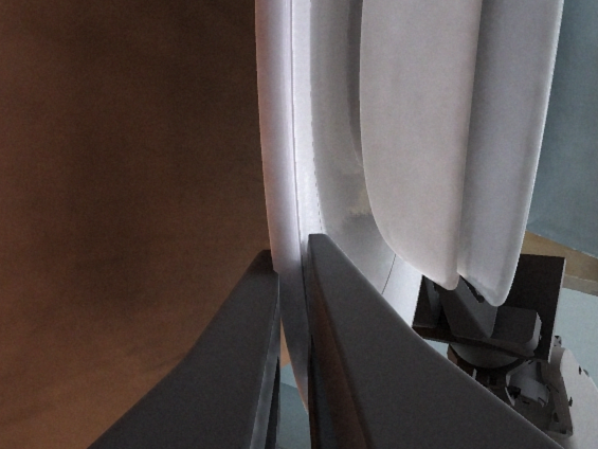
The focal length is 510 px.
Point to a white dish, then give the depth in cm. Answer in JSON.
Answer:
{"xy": [410, 118], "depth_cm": 10.6}

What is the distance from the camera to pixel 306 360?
76 millimetres

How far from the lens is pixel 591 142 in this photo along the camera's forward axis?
11.1 cm

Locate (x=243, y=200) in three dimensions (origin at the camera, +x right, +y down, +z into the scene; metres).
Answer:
(-0.018, -0.008, 0.162)

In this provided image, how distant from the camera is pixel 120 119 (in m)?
0.096

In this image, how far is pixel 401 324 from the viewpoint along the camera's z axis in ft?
0.149

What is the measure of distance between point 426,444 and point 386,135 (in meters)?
0.090

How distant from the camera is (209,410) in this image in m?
0.037

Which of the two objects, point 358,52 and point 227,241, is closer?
point 358,52

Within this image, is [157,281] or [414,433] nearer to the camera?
[414,433]

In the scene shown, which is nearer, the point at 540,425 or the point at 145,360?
the point at 145,360

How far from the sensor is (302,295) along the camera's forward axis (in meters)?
0.068

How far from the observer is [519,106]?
92mm

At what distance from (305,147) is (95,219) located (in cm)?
4.5

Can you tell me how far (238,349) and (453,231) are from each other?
0.265 feet

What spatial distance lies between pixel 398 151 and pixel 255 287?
0.206ft

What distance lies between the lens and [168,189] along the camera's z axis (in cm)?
11.8

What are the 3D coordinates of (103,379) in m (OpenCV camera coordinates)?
(-0.044, 0.035, 0.112)
